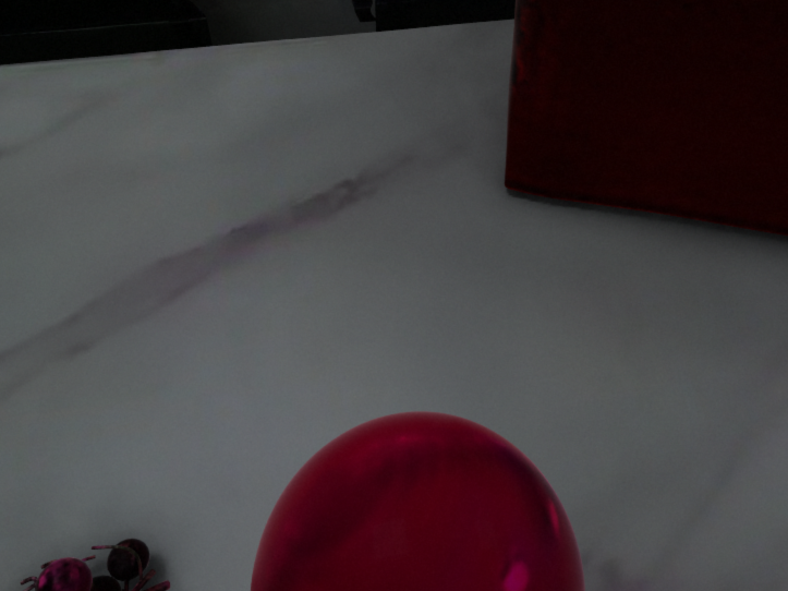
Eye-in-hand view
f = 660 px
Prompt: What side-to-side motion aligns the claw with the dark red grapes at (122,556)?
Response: 12.7 centimeters left

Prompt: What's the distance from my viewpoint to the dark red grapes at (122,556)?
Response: 28.5 centimeters

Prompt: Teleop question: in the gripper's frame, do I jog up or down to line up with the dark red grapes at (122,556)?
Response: down

